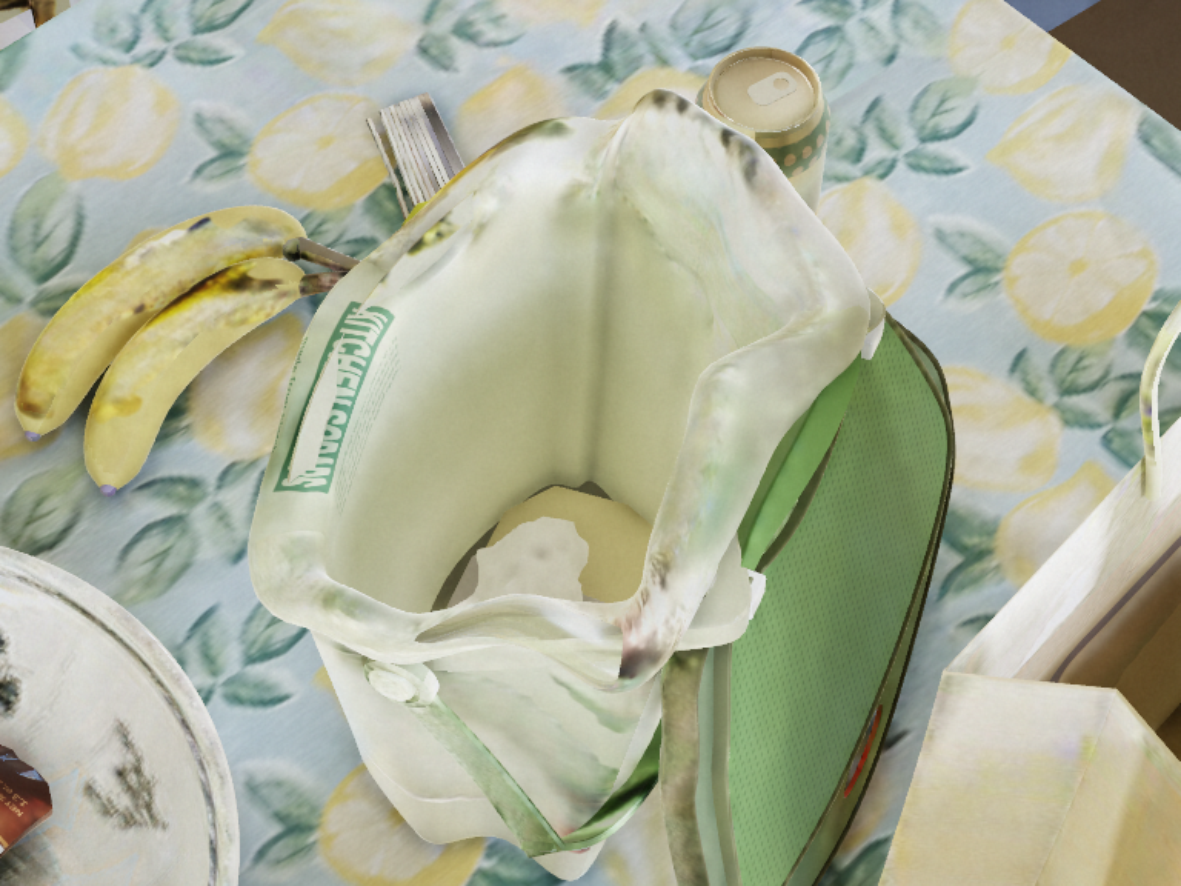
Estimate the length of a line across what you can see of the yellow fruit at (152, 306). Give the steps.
Actual size ≈ 7.1 cm
Opposite edges: (111, 263), (207, 364)
Size in the image = √((207 − 111)² + (364 − 263)²) = 139 px
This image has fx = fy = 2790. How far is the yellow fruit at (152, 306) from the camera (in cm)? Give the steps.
Distance = focal length × actual size ÷ size in the image = 2790 × 7.1 ÷ 139 = 142.5 cm
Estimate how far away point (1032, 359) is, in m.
1.391
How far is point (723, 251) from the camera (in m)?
1.144
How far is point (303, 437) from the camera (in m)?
1.110
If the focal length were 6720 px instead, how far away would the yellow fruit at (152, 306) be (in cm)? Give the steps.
Distance = focal length × actual size ÷ size in the image = 6720 × 7.1 ÷ 139 = 343.3 cm
